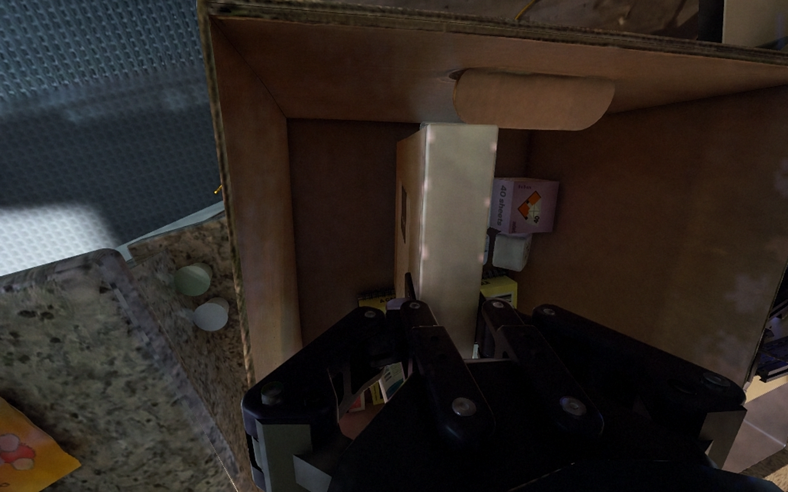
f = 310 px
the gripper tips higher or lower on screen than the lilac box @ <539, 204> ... lower
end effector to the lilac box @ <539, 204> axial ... 19.3 centimetres
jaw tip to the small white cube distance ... 24.6 centimetres
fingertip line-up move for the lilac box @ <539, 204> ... 15.5 centimetres right, 1.4 centimetres up
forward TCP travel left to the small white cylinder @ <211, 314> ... 15.6 centimetres
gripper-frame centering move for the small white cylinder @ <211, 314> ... 21.9 centimetres left, 10.1 centimetres down
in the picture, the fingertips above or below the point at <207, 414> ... above
